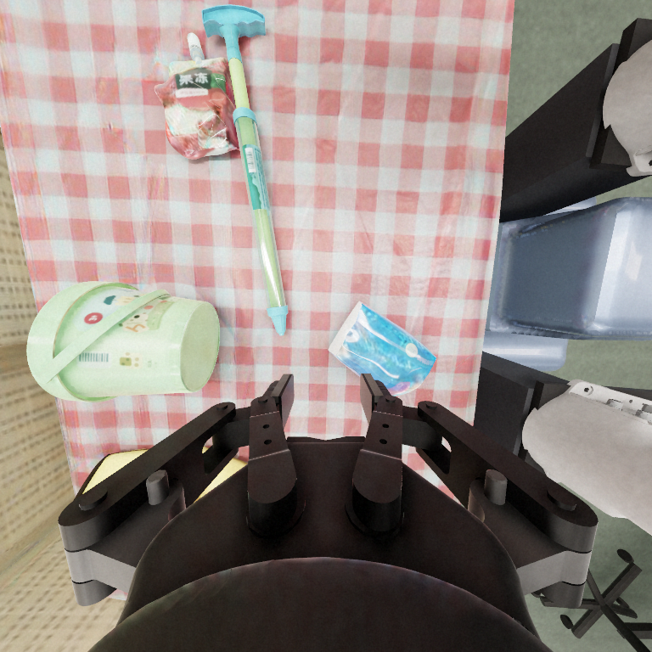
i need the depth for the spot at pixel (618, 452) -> 258 millimeters.
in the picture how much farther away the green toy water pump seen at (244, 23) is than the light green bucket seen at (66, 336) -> 61 millimeters.
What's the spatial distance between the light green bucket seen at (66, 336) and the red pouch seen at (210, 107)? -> 307 millimeters.
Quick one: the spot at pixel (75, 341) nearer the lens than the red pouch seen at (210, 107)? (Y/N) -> Y.
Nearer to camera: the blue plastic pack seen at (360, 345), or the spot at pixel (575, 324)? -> The blue plastic pack seen at (360, 345).
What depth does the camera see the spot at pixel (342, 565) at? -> 22 millimeters.
